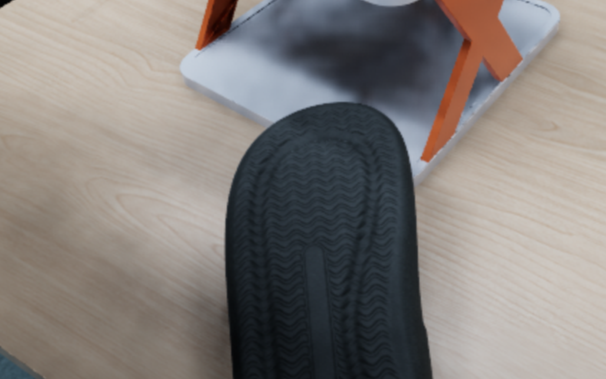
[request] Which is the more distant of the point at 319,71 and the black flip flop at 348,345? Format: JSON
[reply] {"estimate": "point at 319,71"}
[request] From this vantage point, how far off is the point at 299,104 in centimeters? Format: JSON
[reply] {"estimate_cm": 58.8}
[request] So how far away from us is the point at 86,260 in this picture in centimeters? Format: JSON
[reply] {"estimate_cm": 52.4}
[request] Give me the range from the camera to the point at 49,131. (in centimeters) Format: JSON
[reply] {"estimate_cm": 61.6}
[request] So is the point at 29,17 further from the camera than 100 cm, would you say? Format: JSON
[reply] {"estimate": false}
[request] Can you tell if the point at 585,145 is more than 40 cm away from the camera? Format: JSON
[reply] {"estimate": true}
